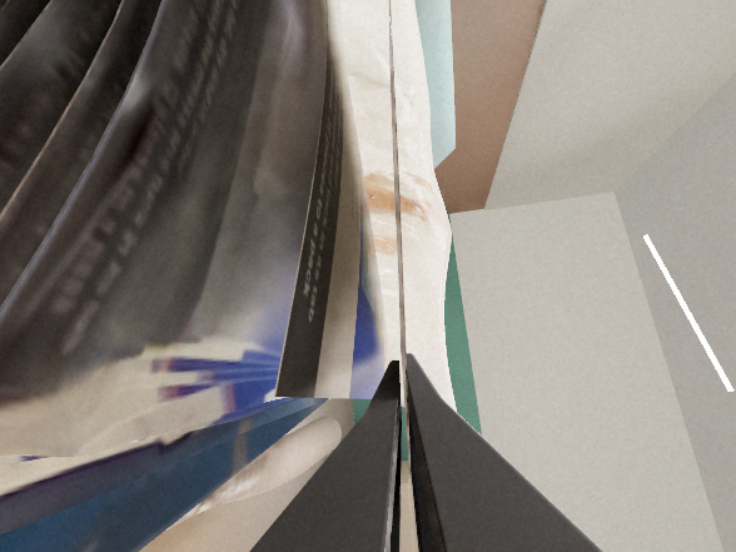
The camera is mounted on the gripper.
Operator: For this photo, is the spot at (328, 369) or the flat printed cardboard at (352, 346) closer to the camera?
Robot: The spot at (328, 369) sits closer.
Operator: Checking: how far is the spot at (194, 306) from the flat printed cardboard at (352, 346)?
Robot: About 7.2 centimeters.
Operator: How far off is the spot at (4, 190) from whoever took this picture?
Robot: Approximately 7.7 centimeters.
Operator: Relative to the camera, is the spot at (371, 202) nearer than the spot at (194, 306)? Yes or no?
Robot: No
